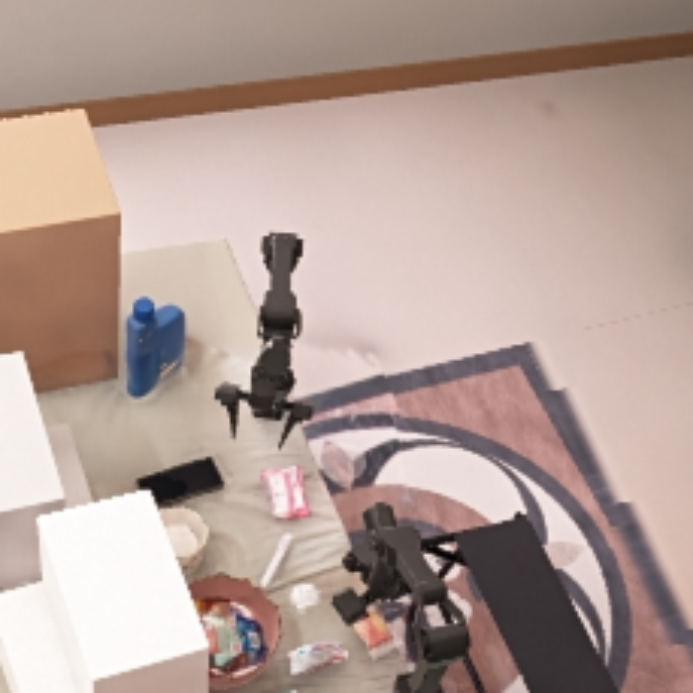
In terms of depth, which comes first from the camera: the white cardboard box near 92,588 or the blue detergent bottle near 146,331? Tell me briefly.
=> The white cardboard box, by the look of it.
Out of the spot at 101,261 and the spot at 543,325, which one is the farther away? Tell me briefly.
=> Farther: the spot at 543,325
Judging by depth only, is the spot at 428,267 nearer to the viewer than the spot at 125,652?
=> no
Relative to the camera, is the spot at 567,192 nearer than the spot at 591,561?
=> no
